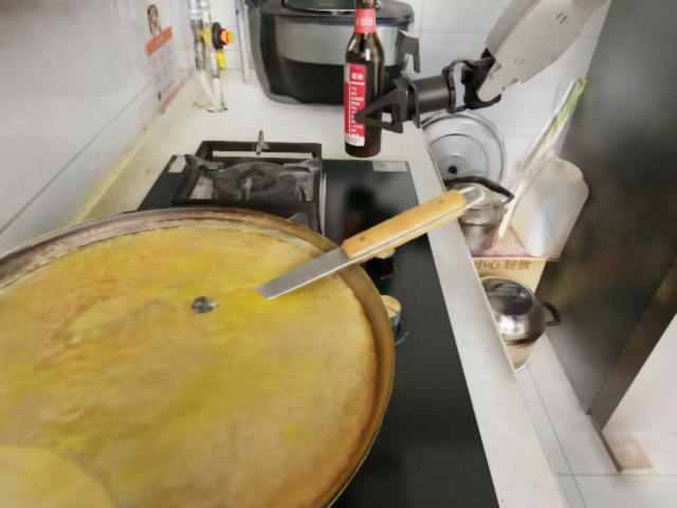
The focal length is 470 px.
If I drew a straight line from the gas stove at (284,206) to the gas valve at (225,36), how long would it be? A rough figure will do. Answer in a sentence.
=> distance from the gas stove at (284,206) to the gas valve at (225,36) is roughly 23 in
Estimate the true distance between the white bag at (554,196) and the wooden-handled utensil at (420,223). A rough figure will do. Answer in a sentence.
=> The real-world distance between the white bag at (554,196) and the wooden-handled utensil at (420,223) is approximately 49 in.
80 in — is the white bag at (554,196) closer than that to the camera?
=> yes
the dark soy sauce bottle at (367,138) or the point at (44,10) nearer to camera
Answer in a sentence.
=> Between the dark soy sauce bottle at (367,138) and the point at (44,10), the one that comes first in depth is the point at (44,10).
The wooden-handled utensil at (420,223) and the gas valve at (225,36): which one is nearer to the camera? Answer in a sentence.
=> In this photo, of the wooden-handled utensil at (420,223) and the gas valve at (225,36), the one closer to the camera is the wooden-handled utensil.
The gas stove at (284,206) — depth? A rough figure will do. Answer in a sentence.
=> From the look of it, the gas stove at (284,206) is 26 in from the camera.
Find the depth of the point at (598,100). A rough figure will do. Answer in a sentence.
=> The estimated depth of the point at (598,100) from the camera is 52 in.
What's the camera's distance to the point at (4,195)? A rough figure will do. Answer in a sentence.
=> The distance from the camera to the point at (4,195) is 20 in.
